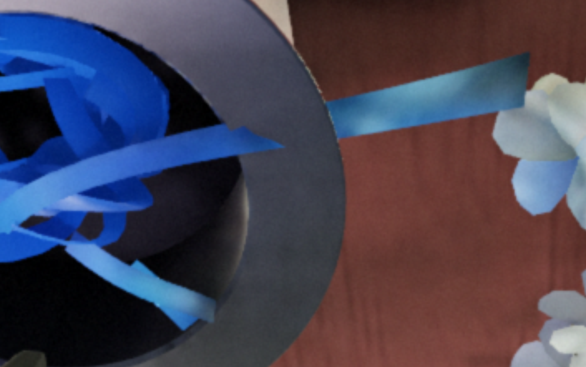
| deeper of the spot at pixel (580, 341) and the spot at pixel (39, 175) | the spot at pixel (580, 341) |
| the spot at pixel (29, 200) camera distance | 4.9 inches |
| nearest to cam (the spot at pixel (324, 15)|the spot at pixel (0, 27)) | the spot at pixel (0, 27) |
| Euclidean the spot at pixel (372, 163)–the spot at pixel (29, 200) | 5.1 inches |
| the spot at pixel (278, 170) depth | 4.8 inches |
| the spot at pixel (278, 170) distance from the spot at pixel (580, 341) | 3.5 inches |
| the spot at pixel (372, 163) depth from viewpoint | 9.5 inches |
